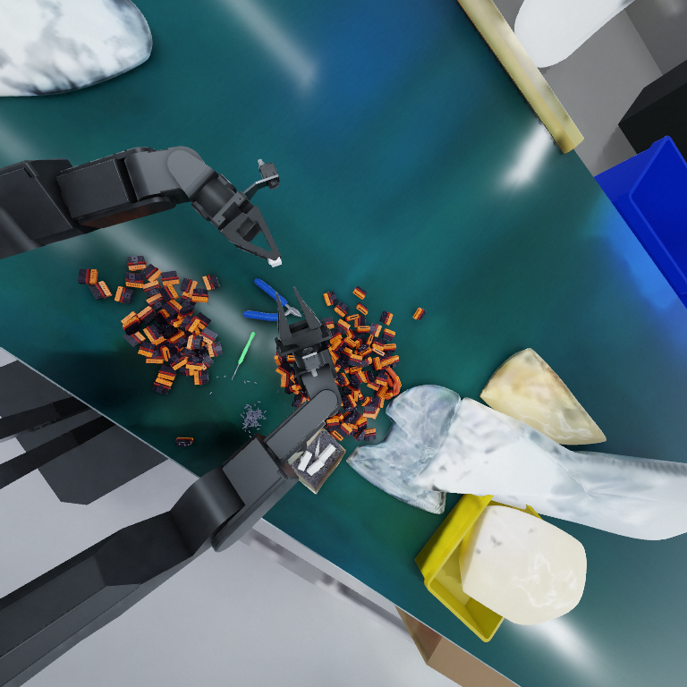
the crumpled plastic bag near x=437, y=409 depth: 0.87 m
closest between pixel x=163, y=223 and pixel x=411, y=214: pixel x=163, y=223
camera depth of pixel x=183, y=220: 0.71 m
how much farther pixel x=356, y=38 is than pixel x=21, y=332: 0.22 m
